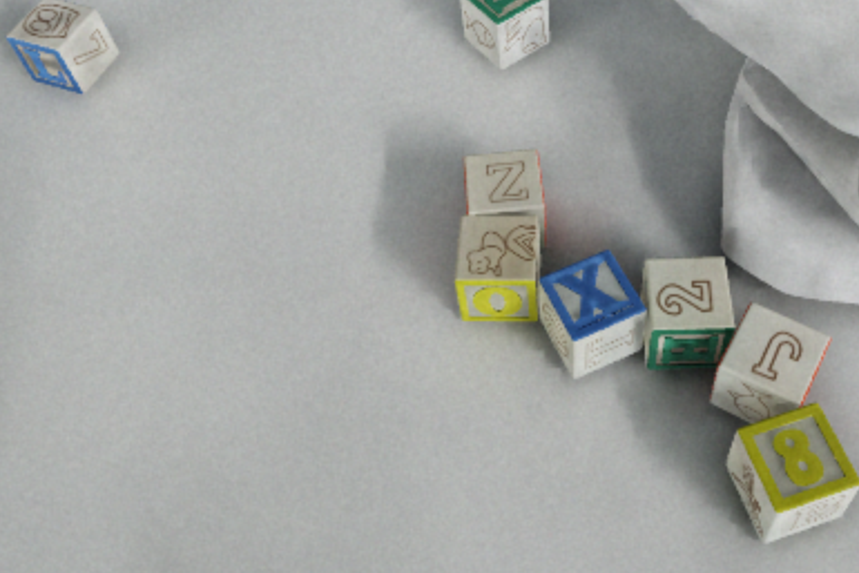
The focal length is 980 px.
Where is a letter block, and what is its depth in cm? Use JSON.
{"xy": [757, 384], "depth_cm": 33.0}
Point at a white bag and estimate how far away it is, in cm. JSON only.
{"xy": [851, 130], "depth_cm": 33.7}
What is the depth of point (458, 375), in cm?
36.9
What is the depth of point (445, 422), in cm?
35.8
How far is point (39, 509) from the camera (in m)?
0.343
